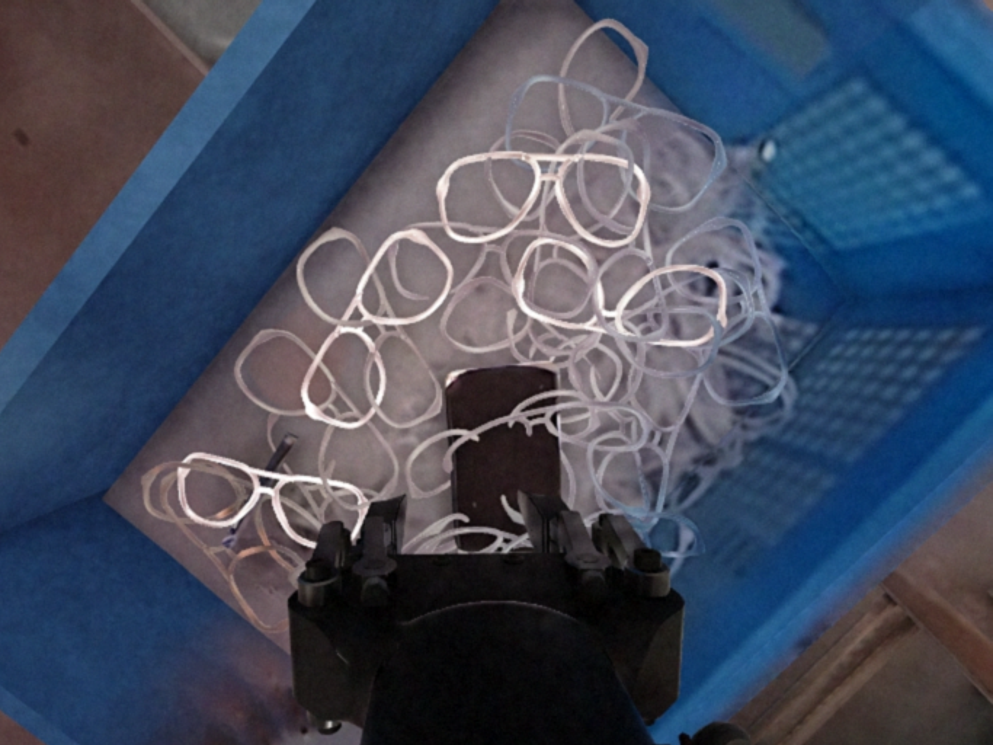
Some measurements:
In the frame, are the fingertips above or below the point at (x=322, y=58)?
below
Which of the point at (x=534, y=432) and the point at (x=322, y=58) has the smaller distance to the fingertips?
point at (x=534, y=432)
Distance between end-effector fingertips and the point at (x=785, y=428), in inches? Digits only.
11.2
